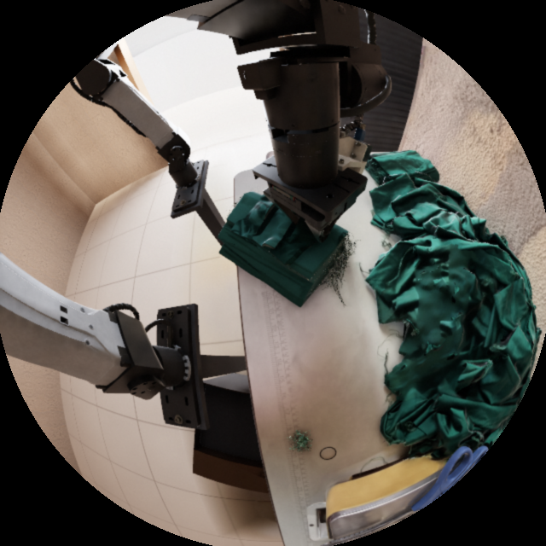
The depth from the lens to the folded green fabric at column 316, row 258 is 10 inches.
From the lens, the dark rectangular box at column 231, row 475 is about 15 inches away.
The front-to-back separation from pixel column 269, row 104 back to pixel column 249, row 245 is 8 inches.
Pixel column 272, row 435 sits 8 inches from the camera.
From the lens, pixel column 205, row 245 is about 48 inches away.
